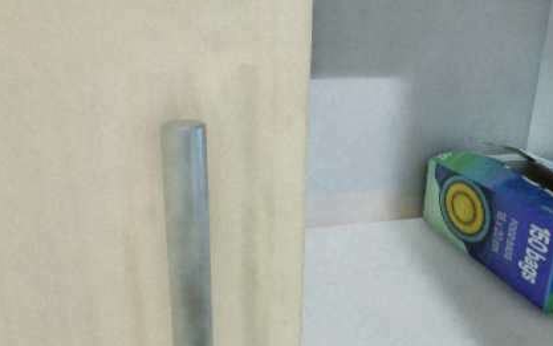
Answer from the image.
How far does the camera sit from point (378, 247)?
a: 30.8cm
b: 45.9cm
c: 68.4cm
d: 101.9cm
b
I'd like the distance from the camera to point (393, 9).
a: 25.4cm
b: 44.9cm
b
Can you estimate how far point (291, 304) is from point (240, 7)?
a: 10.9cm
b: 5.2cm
a
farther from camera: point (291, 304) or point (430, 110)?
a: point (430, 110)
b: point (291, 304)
a
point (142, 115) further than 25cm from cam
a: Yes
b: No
b
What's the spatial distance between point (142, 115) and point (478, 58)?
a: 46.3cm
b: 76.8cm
a
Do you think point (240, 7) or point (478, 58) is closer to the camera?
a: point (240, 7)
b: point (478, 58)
a
